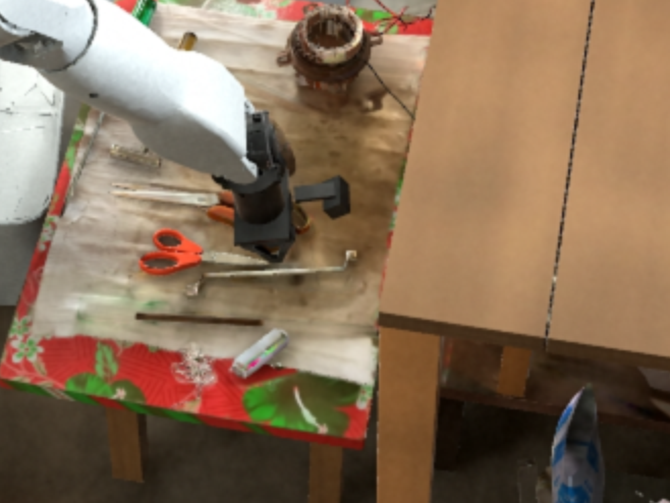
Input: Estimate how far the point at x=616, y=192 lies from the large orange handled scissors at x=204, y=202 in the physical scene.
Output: 0.70 metres
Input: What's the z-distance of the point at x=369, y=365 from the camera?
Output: 2.72 metres
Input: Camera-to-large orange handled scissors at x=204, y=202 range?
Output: 2.84 metres
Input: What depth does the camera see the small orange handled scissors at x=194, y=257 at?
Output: 2.79 metres
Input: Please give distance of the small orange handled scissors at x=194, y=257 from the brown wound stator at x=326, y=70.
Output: 0.31 metres
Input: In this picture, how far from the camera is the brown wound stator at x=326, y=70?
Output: 2.91 metres
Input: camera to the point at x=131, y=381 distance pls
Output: 2.70 metres
